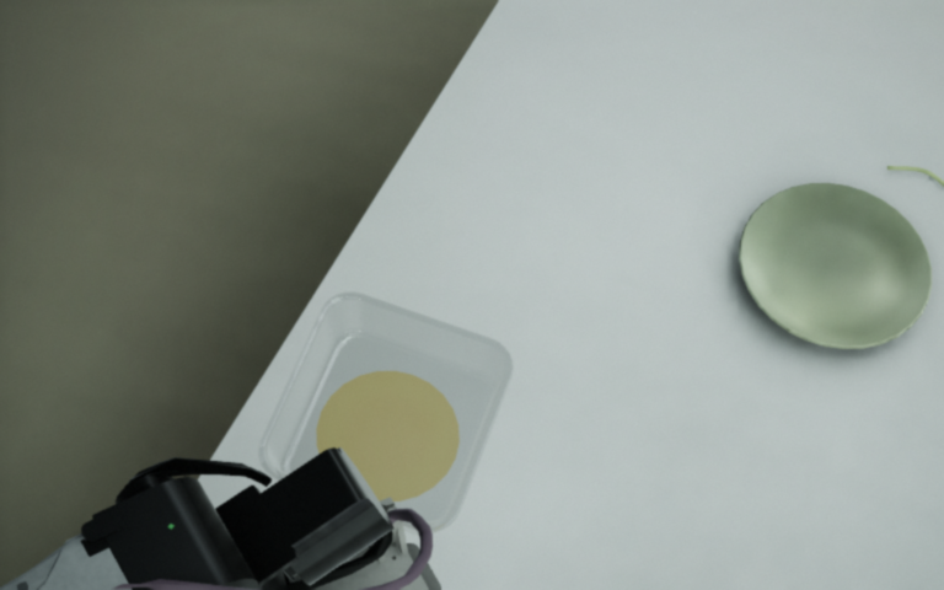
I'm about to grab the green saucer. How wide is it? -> 0.5 feet
